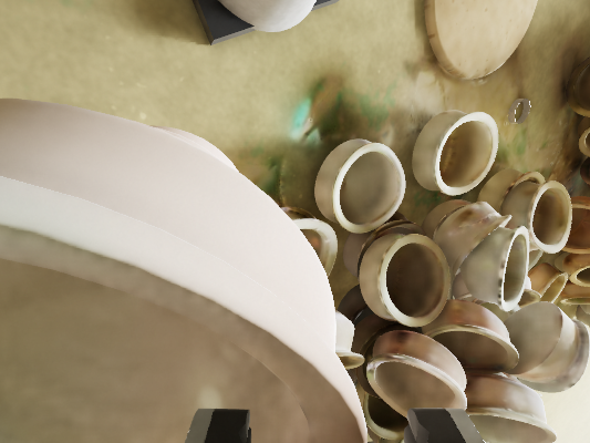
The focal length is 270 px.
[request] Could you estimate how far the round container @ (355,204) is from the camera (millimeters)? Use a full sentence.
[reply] The round container @ (355,204) sits 449mm from the camera.
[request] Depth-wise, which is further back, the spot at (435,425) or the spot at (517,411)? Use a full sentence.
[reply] From the camera's viewpoint, the farther of the spot at (435,425) and the spot at (517,411) is the spot at (517,411).
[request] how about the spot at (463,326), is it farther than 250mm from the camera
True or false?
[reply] true
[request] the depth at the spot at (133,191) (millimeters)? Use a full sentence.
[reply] The spot at (133,191) sits 49mm from the camera.
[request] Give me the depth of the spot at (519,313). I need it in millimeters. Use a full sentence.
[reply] The camera is separated from the spot at (519,313) by 471mm.
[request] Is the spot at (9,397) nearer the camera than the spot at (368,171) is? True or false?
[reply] true
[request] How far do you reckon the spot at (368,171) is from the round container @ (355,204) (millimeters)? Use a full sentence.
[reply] The real-world distance between the spot at (368,171) and the round container @ (355,204) is approximately 57mm.
